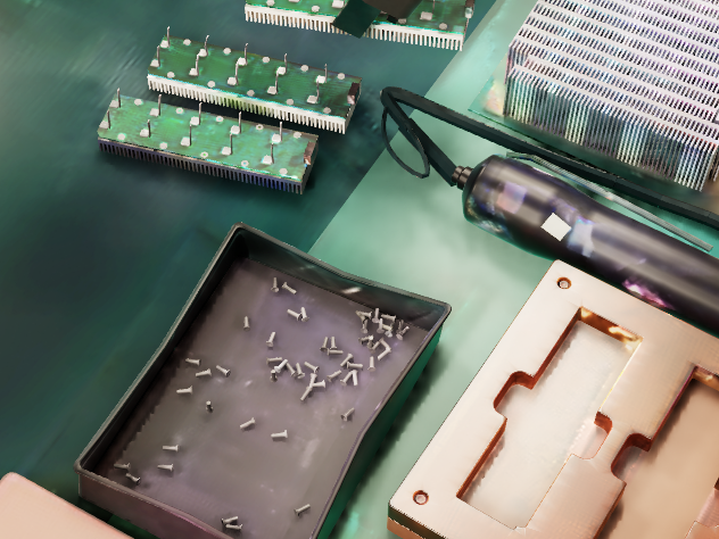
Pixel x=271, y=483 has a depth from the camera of 38 inches.
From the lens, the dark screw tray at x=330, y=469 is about 38 inches away.
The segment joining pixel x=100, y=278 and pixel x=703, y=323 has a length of 17 inches.
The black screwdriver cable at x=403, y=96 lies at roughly 43 inches from the camera.
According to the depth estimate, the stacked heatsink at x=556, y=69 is 44 inches from the camera.
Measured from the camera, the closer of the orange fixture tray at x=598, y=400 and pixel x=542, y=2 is the orange fixture tray at x=598, y=400.
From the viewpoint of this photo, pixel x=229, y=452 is 38 inches away.
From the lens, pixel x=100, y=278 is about 42 inches away.
